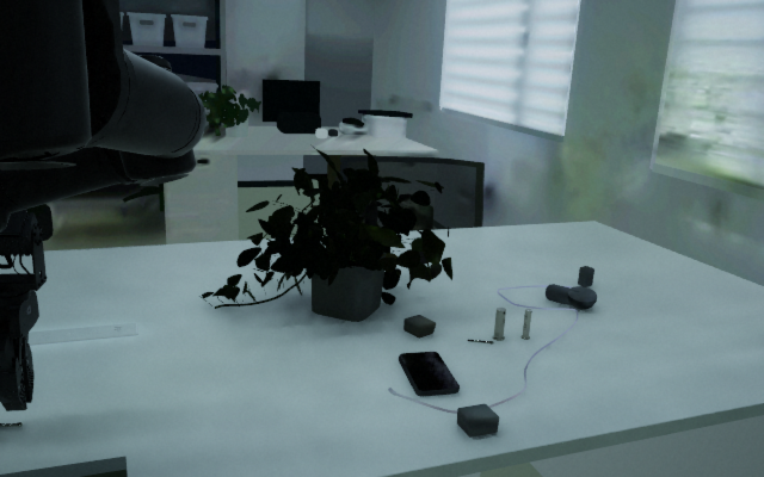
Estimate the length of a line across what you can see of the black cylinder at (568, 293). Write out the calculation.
Actual span: about 11.8 cm
Endpoints: (546, 287), (595, 302)
Apparent span = sqrt((595 - 546)^2 + (302 - 287)^2) = 51 px
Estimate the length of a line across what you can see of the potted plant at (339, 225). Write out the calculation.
Actual span: about 32.0 cm
Endpoints: (331, 317), (345, 168)
Apparent span = sqrt((345 - 331)^2 + (317 - 168)^2) = 150 px
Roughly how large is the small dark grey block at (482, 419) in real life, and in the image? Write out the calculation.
Actual span: about 6.5 cm
Endpoints: (457, 423), (498, 417)
Apparent span = sqrt((498 - 457)^2 + (423 - 417)^2) = 41 px
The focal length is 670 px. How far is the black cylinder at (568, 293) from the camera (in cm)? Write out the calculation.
Depth = focal length * actual span / apparent span = 670 * 11.8 / 51 = 155.0 cm
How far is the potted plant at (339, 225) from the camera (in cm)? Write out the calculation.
Depth = focal length * actual span / apparent span = 670 * 32.0 / 150 = 142.9 cm
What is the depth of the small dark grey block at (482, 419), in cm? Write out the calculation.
Depth = focal length * actual span / apparent span = 670 * 6.5 / 41 = 106.2 cm
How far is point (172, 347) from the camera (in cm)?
126.5
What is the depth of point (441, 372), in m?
1.193
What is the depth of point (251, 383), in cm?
114.7
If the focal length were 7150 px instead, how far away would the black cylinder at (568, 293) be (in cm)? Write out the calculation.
Depth = focal length * actual span / apparent span = 7150 * 11.8 / 51 = 1654.3 cm
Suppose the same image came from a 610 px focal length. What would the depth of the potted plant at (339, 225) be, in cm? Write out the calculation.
Depth = focal length * actual span / apparent span = 610 * 32.0 / 150 = 130.1 cm
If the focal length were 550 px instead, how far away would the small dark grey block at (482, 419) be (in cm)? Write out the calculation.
Depth = focal length * actual span / apparent span = 550 * 6.5 / 41 = 87.2 cm
